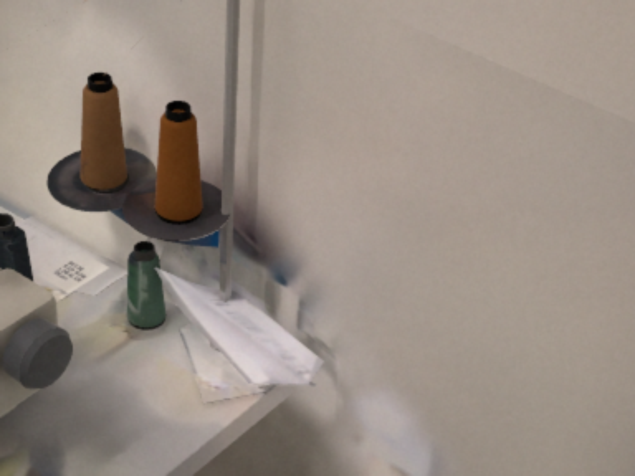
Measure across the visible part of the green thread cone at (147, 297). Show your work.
True size ≈ 12.1 cm
Endpoints: (147, 241), (147, 330)
Size in the image = 330 - 241 = 89 px
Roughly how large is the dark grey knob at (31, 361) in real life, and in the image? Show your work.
True size ≈ 7.3 cm
Endpoints: (18, 383), (56, 325)
Size in the image = √((56 - 18)² + (383 - 325)²) = 69 px
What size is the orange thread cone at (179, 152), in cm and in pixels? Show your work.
True size ≈ 15.0 cm
Endpoints: (179, 101), (179, 224)
Size in the image = 224 - 101 = 123 px
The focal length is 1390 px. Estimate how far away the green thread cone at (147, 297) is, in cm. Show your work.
Distance = focal length × true size / size in the image = 1390 × 12.1 / 89 = 189.0 cm
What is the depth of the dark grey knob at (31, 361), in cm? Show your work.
Distance = focal length × true size / size in the image = 1390 × 7.3 / 69 = 147.1 cm
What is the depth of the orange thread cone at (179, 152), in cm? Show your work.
Distance = focal length × true size / size in the image = 1390 × 15.0 / 123 = 169.5 cm
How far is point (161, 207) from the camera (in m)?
1.650
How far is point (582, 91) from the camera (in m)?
1.346
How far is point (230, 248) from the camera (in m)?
1.719
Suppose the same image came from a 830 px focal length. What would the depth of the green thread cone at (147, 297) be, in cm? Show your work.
Distance = focal length × true size / size in the image = 830 × 12.1 / 89 = 112.8 cm
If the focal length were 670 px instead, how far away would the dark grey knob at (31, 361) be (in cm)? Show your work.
Distance = focal length × true size / size in the image = 670 × 7.3 / 69 = 70.9 cm
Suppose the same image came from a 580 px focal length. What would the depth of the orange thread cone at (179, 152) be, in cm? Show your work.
Distance = focal length × true size / size in the image = 580 × 15.0 / 123 = 70.7 cm
